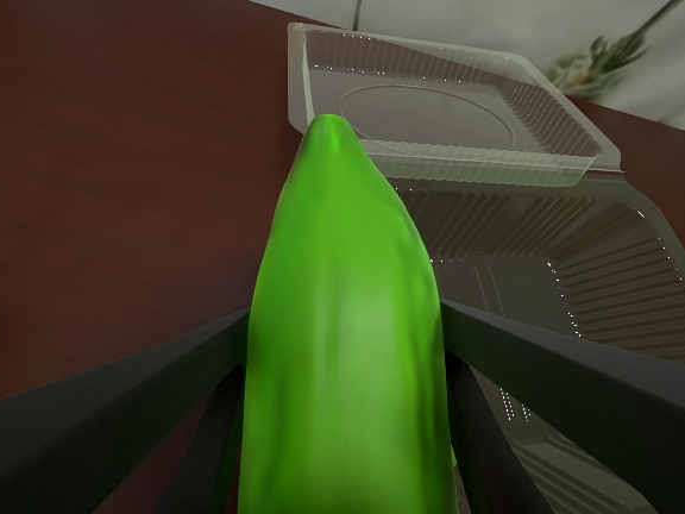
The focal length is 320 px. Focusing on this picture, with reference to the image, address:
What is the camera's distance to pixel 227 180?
0.22m

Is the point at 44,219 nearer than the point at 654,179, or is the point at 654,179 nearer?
the point at 44,219

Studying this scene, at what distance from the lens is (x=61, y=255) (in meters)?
0.18

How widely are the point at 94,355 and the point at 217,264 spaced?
0.07 meters

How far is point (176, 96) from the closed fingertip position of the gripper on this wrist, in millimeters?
244

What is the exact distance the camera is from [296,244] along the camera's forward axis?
0.07 meters

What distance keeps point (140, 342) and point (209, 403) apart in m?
0.12

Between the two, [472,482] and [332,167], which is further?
[332,167]

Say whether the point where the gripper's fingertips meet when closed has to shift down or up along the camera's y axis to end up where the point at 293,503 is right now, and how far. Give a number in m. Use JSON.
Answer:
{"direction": "down", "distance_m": 0.024}

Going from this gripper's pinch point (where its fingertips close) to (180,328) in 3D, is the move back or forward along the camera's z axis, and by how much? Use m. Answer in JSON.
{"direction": "forward", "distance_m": 0.084}

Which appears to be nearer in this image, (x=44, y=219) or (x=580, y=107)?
(x=44, y=219)

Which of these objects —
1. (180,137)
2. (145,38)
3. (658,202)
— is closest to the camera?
(180,137)

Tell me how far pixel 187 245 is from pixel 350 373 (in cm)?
16.6

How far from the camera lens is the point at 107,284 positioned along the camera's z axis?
17.5 cm

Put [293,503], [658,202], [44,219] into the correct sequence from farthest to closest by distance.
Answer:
[658,202]
[44,219]
[293,503]

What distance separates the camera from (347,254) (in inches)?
2.78

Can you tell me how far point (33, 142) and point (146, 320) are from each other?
0.490 feet

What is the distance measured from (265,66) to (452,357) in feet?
0.95

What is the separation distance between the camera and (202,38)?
0.28 metres

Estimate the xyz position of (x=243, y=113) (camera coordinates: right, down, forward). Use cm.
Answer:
(-7.8, -11.2, 24.7)

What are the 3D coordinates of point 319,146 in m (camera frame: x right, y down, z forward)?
(-0.006, -0.030, 0.086)

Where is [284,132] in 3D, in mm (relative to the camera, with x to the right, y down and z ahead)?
(-45, -96, 247)

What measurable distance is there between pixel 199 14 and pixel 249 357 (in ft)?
1.14

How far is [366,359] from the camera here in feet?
0.21

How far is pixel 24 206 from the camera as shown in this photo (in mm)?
184

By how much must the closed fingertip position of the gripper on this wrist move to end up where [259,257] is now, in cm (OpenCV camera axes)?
(-5.2, -1.8, 11.1)

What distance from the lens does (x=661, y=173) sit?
12.33 inches
